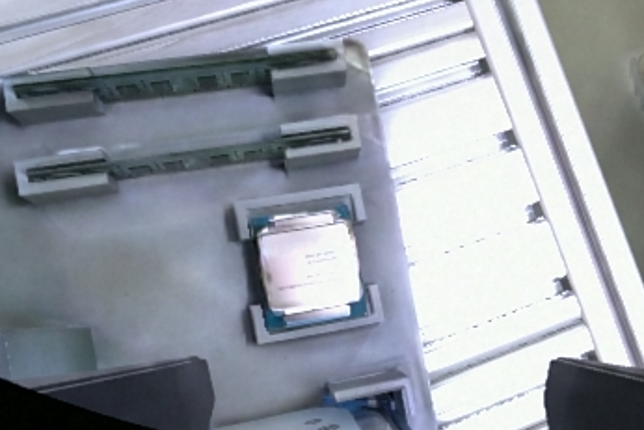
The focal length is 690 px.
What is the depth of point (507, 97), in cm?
35.6
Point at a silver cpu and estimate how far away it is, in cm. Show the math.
Location: (324, 261)
Edge pixels: (298, 212), (319, 325)
Apparent span = √((319 - 298)² + (325 - 212)²) = 115 px
True span ≈ 5.2 cm
Depth = focal length × true span / apparent span = 690 × 5.2 / 115 = 31.2 cm
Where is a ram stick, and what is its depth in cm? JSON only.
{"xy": [183, 82], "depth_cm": 30.8}
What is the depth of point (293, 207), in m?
0.32
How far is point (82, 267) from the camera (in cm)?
31.0
